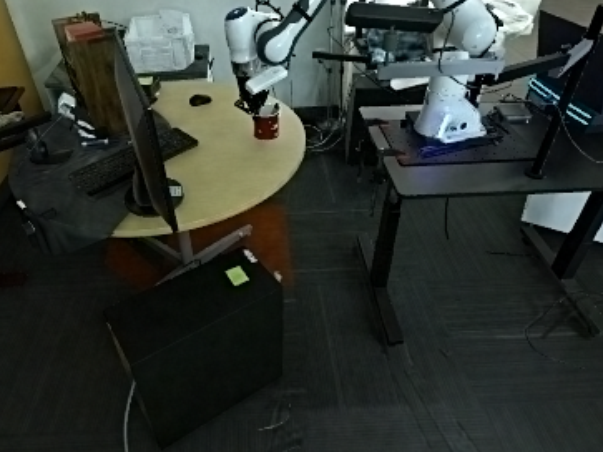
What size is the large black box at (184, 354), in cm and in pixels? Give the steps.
True size ≈ 50.8 cm
Endpoints: (129, 380), (283, 310)
Apparent size = √((283 - 129)² + (380 - 310)²) = 169 px
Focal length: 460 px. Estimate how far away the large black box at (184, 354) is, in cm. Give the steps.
Distance = focal length · true size / apparent size = 460 · 50.8 / 169 = 138.3 cm
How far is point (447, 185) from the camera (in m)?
1.37
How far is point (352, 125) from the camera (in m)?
2.65
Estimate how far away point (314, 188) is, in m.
2.66
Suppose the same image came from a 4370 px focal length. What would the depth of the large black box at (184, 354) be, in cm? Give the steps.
Distance = focal length · true size / apparent size = 4370 · 50.8 / 169 = 1313.6 cm
